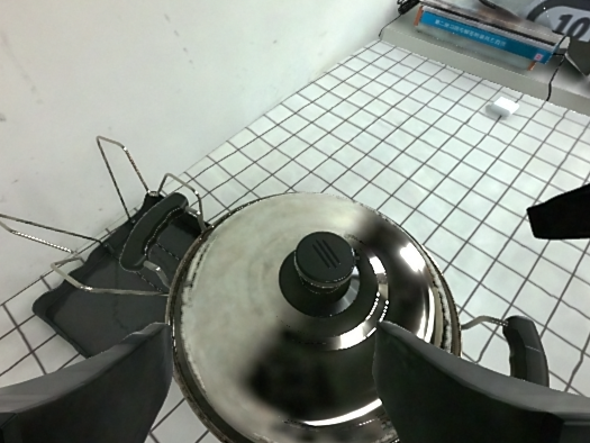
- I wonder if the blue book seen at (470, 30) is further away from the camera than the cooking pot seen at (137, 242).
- yes
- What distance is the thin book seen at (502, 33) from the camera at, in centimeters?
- about 70.3 centimeters
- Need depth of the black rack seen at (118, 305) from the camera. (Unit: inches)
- about 14.1 inches
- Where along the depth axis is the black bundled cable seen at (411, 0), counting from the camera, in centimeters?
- about 79.6 centimeters
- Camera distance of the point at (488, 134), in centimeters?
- about 59.7 centimeters
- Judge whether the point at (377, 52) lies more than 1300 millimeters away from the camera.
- no
